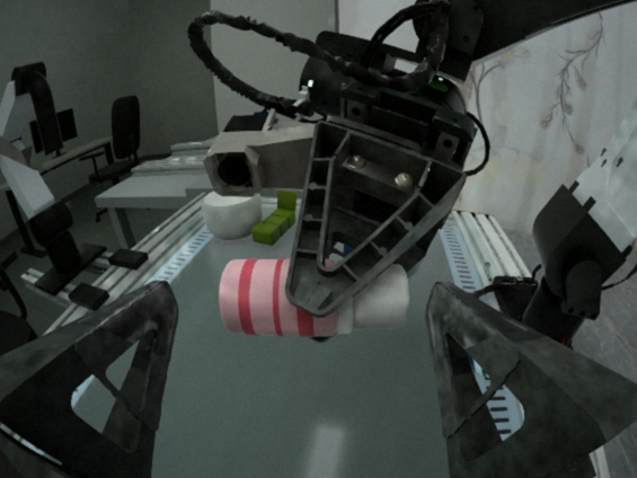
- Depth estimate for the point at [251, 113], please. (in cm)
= 132.8
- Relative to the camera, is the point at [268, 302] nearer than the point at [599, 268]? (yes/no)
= yes
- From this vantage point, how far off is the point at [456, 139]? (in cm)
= 11.0
